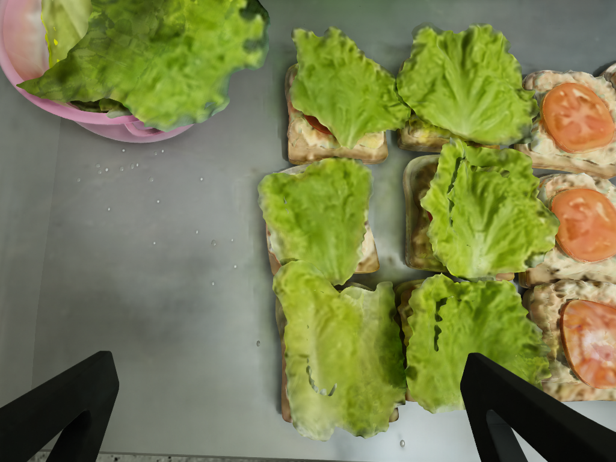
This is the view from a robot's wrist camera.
Q1. What's the distance from my viewpoint to the tomato slice at (574, 117)?
A) 17.8 centimetres
B) 32.7 centimetres
A1. B)

Q2. Say the depth of pixel (327, 109).
A) 29.8 centimetres
B) 53.9 centimetres
A2. A)

Q3. Distance of pixel (361, 344) from the lens?
A) 26.5 centimetres
B) 45.9 centimetres
A3. A)

Q4. Depth to pixel (417, 96), please.
A) 31.6 centimetres
B) 15.8 centimetres
A4. A)

Q5. How far is it from pixel (518, 286) over to the tomato slice at (574, 117)?
A) 28.7 centimetres
B) 15.4 centimetres
A5. B)

